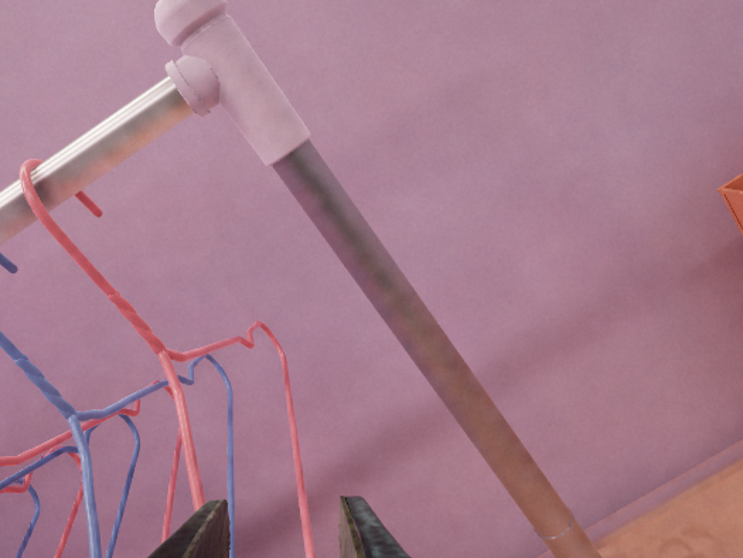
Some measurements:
How far ahead of your fingertips is the blue hanger @ (95, 540), counting only the way the gripper faces in inches? Leave out the unit.

2.1

Is the blue hanger @ (95, 540) to the gripper's left or to its right?

left

Which one's nearer to the gripper jaws — the point at (490, 445) or the point at (286, 170)?

point at (286, 170)

How far away from the fingertips is the point at (197, 169) in inches? Leave out the unit.

17.4

